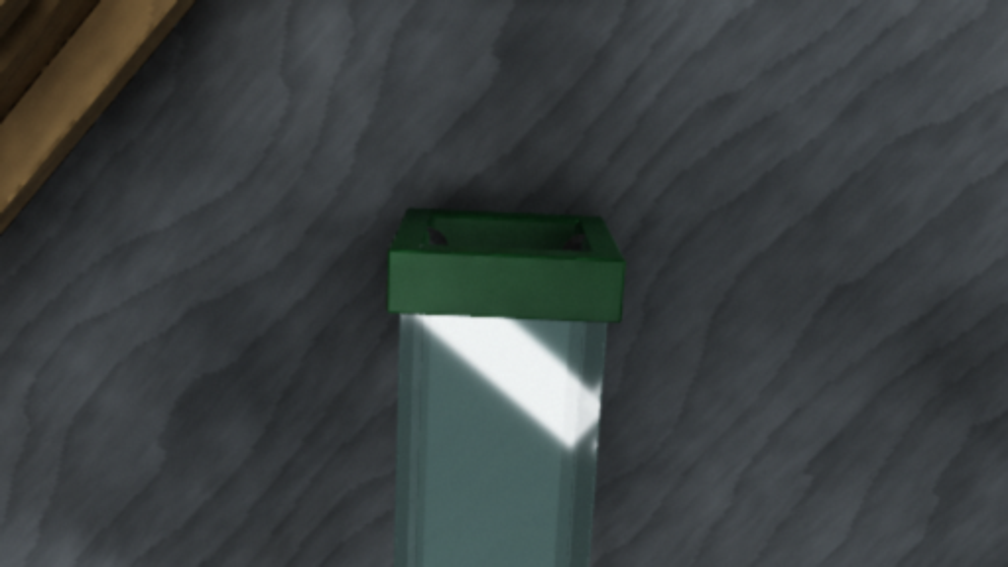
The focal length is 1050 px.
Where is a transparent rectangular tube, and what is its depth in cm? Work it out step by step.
Pixel: (546, 286)
Opposite edges: (397, 387), (601, 387)
Apparent span = 601 - 397 = 204 px
Actual span ≈ 2.1 cm
Distance = focal length × actual span / apparent span = 1050 × 2.1 / 204 = 10.8 cm
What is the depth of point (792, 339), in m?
0.128
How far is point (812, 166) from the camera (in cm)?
12.3
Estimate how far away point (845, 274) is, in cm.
12.6
